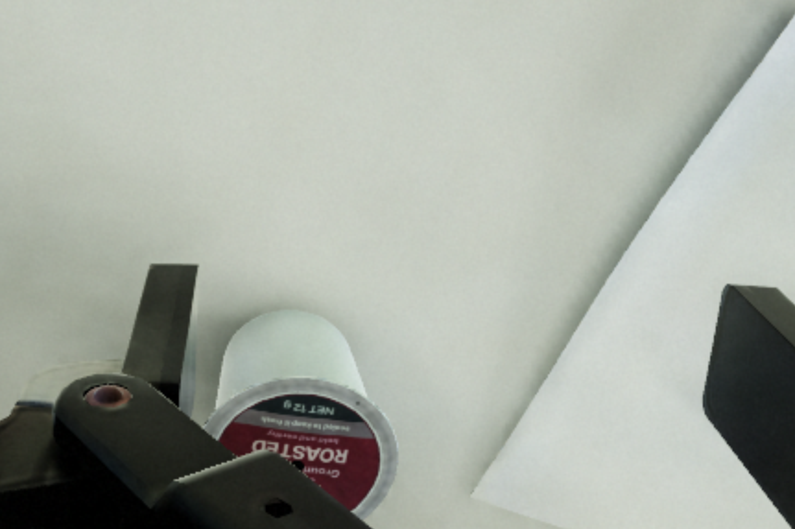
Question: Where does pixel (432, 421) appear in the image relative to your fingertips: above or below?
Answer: Below.

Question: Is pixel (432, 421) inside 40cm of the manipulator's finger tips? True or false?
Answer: True.

